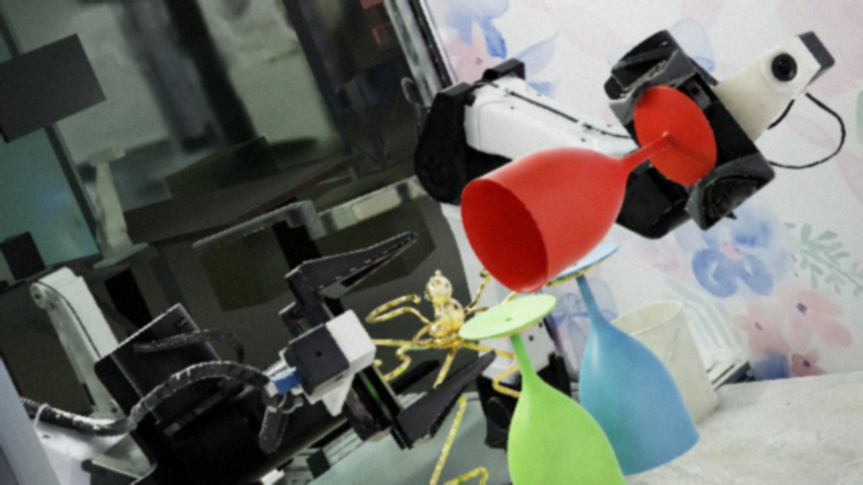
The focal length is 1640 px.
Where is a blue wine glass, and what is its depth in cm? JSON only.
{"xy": [618, 387], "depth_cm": 125.7}
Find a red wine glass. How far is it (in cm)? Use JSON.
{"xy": [526, 216], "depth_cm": 112.1}
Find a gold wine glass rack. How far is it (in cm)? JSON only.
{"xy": [438, 291], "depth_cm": 128.0}
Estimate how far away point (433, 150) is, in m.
1.522
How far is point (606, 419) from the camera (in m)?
1.263
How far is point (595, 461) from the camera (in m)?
1.189
